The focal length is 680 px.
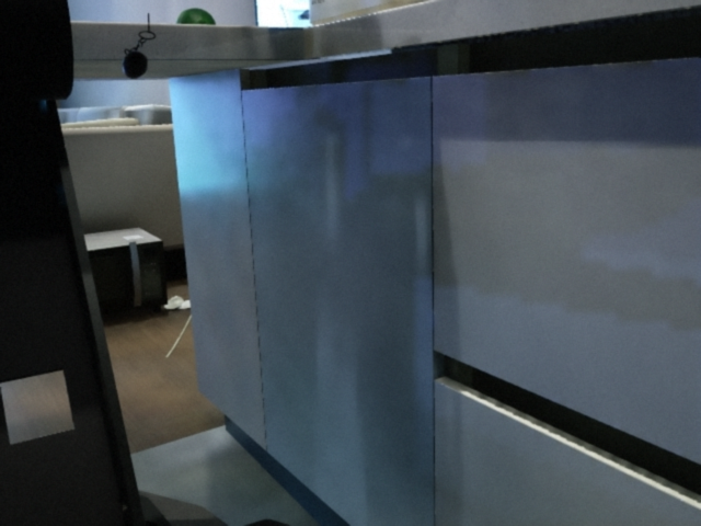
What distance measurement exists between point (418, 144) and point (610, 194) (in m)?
0.25

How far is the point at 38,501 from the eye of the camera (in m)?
0.49

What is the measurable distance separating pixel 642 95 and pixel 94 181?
245.7 cm

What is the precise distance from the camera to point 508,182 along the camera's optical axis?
25.65 inches

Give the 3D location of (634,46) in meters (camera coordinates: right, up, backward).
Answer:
(0.237, 0.180, -0.563)

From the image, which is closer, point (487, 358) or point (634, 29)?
point (634, 29)

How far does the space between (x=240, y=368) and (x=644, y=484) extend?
2.828 ft

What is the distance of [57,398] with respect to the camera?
181.6 centimetres

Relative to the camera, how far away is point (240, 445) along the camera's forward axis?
1520 mm

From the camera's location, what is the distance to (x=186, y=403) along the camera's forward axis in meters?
1.75

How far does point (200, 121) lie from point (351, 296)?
1.786 feet

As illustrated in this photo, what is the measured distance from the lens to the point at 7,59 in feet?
1.55

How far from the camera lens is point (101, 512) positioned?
0.51 m

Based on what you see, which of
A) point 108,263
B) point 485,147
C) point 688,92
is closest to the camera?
point 688,92

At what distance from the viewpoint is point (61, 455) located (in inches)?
20.11

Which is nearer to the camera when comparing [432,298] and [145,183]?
[432,298]

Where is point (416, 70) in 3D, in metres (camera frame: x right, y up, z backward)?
(0.078, 0.227, -0.796)
